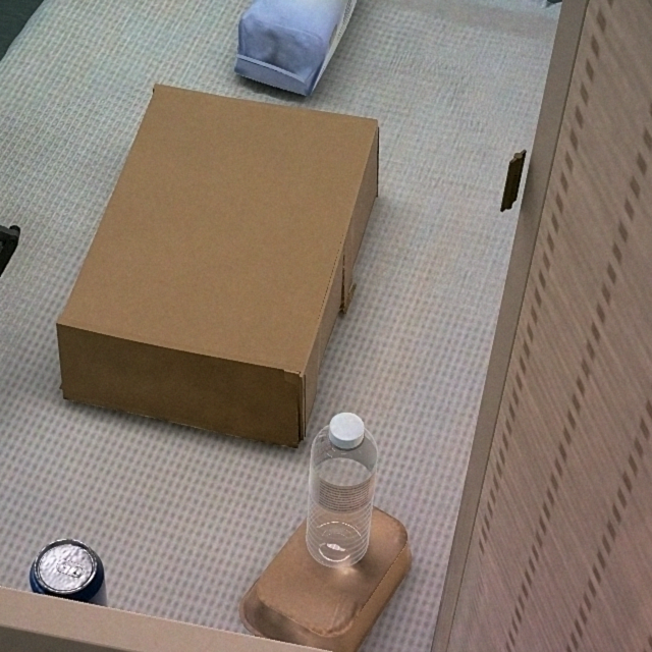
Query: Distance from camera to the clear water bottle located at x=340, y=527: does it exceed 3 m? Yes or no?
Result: no
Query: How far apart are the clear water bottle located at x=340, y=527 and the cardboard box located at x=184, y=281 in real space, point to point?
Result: 0.33 m
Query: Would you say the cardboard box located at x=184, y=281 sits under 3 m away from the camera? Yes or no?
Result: yes
